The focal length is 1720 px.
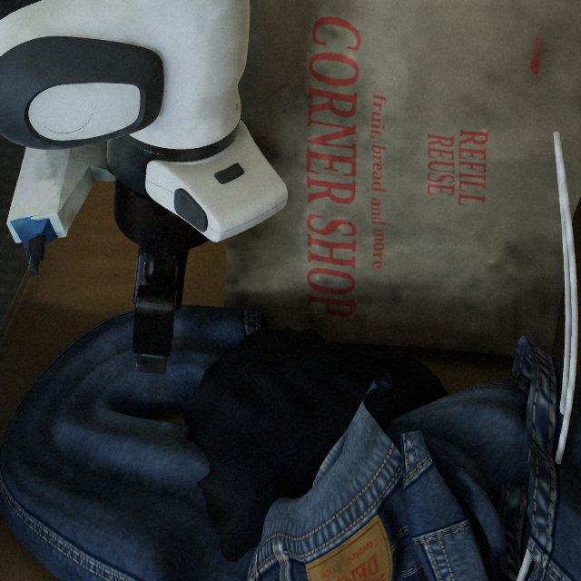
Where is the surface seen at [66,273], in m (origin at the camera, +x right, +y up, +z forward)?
(-0.192, 0.014, 1.476)

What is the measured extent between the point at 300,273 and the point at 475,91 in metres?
0.222

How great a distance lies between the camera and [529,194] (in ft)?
4.116

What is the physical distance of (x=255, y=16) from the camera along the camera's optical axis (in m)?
1.237

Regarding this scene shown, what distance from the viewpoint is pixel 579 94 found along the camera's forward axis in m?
1.197

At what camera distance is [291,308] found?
1360 millimetres

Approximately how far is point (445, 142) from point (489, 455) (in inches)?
9.40

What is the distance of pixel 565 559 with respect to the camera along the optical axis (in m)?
1.036

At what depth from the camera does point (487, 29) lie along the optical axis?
1171 millimetres

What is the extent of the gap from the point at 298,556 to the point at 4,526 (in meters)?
0.260

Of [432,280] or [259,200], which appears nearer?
[259,200]

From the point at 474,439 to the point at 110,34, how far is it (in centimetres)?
35.3

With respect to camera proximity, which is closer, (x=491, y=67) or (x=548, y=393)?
(x=548, y=393)

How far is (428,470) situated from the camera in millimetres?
1088

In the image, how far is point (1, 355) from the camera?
4.638 feet

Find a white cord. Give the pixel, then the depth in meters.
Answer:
(566, 222), 1.122 meters

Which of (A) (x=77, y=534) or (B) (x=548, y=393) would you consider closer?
(B) (x=548, y=393)

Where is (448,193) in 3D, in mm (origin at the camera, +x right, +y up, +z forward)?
(116, 71, 1267)
